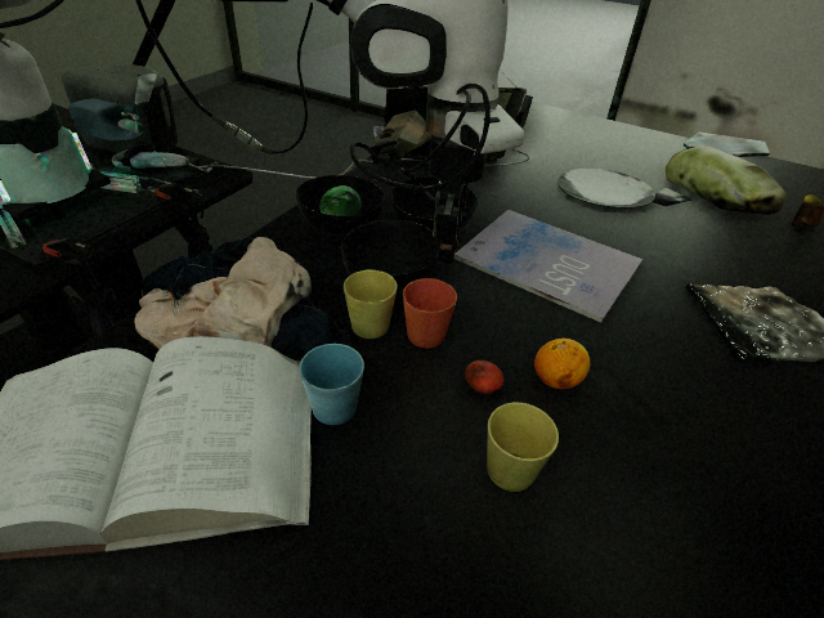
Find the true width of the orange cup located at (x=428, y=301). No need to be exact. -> 0.07 metres
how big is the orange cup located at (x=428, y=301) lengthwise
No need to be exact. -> 0.10 metres
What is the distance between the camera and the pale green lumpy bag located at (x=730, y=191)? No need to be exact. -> 1.08 metres
